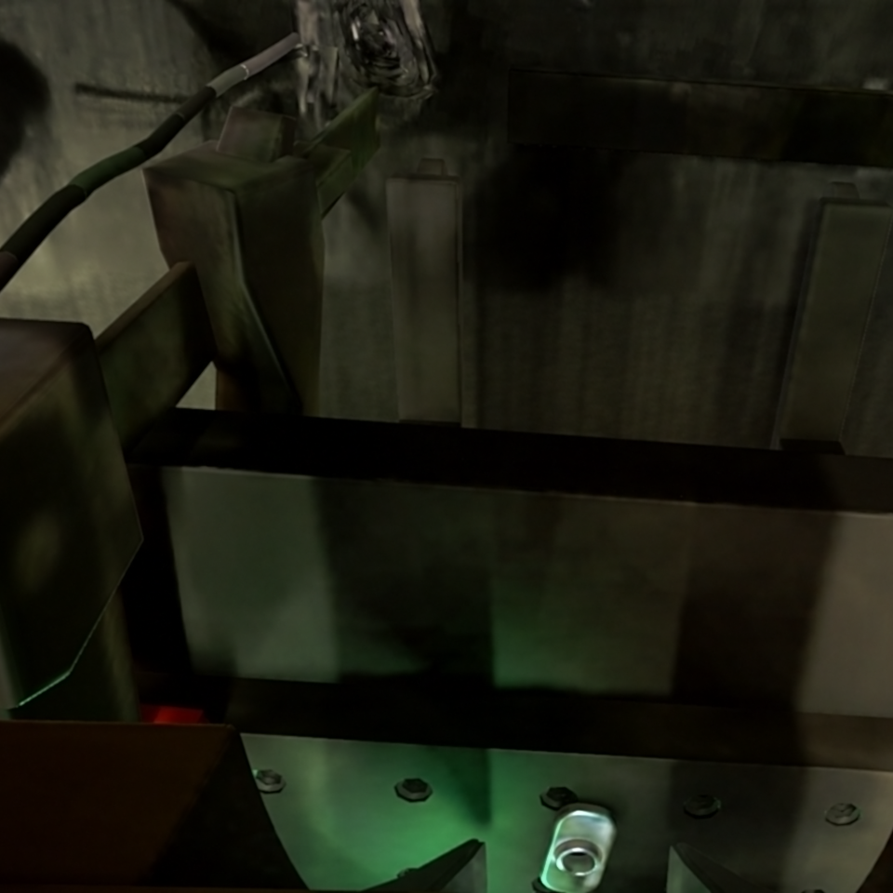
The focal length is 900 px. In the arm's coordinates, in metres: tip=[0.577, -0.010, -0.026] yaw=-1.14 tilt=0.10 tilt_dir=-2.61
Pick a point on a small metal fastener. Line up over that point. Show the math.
Small metal fastener: at (593, 832)
Where the gripper would land: (577, 826)
Gap right in the image ≈ 0.003 m
Gap up in the image ≈ -0.001 m
Image right, in the arm's axes = (cos(yaw), sin(yaw)) = (cos(-1.14), sin(-1.14)) = (0.418, -0.909)
Image up, in the arm's axes = (-sin(yaw), cos(yaw)) = (0.909, 0.418)
Move = gap right * image right + gap up * image up = 0.003 * (0.418, -0.909) + (-0.001) * (0.909, 0.418) = (0.000, -0.003) m
Target = tip + move = (0.577, -0.010) + (0.000, -0.003) = (0.577, -0.013) m
Length of the move = sqrt(0.000^2 + (-0.003)^2) = 0.003 m
Lined up to begin with (within 0.02 m)? 0.003 < 0.02, so yes
